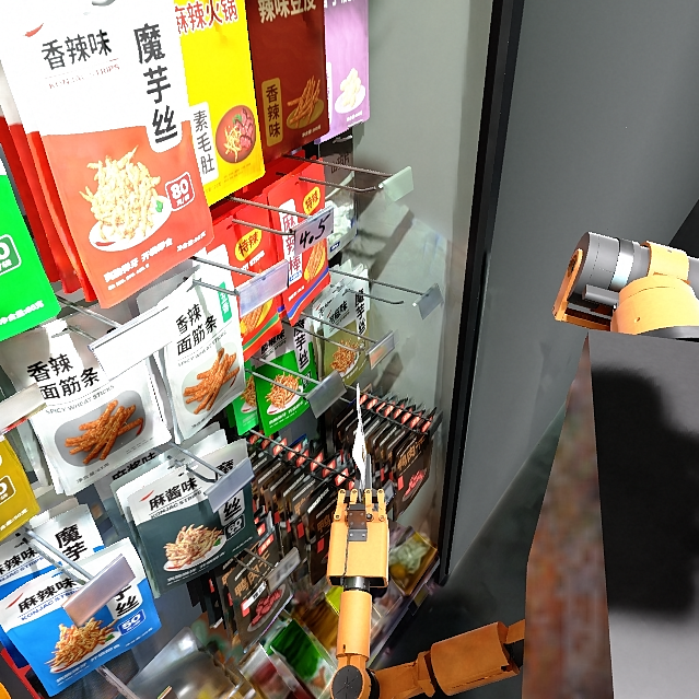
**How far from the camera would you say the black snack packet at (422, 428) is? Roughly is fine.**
Estimated at 147 centimetres.

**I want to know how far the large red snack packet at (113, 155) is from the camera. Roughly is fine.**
62 centimetres, roughly.

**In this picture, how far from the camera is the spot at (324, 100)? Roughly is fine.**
The spot at (324, 100) sits about 103 centimetres away.

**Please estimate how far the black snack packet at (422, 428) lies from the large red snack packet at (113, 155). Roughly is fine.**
Roughly 102 centimetres.

